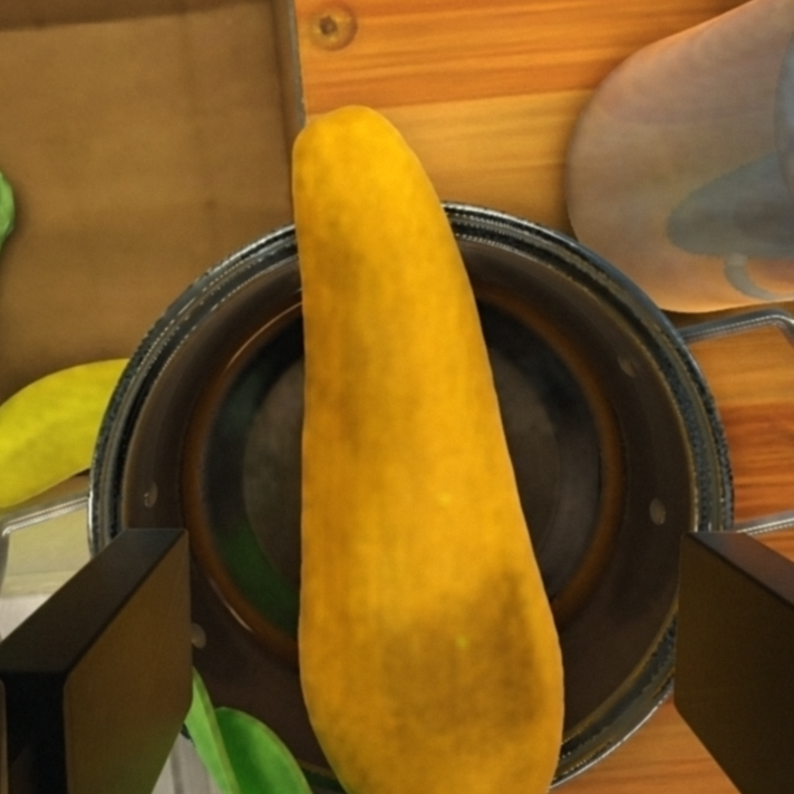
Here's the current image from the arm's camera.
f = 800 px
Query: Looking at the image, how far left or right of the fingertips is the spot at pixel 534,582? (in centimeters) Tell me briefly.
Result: 1.6 cm to the right, approximately.
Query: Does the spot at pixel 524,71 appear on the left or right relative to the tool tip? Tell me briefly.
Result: Right, as far as I can tell.
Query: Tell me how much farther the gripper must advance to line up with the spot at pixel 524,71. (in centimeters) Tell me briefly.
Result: Roughly 5.3 cm ahead of the tips.
